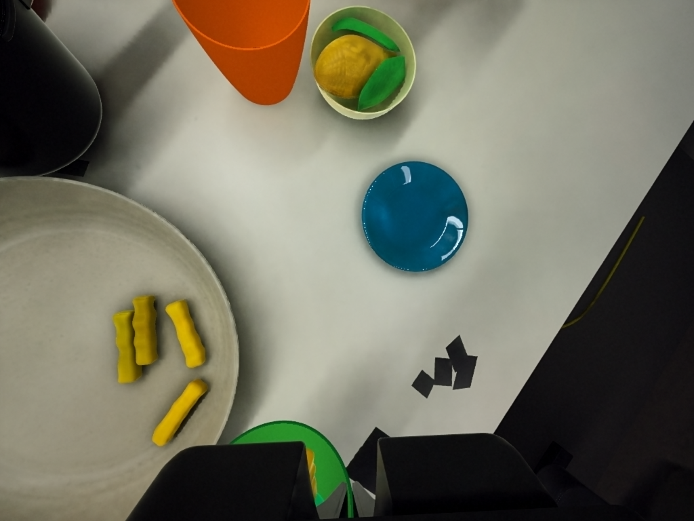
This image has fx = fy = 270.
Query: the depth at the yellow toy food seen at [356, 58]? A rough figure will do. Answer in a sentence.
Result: It's 18 cm away.
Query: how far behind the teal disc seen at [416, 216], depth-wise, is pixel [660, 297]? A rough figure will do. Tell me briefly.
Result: by 96 cm
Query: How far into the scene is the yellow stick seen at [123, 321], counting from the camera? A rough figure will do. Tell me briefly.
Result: Looks like 20 cm.
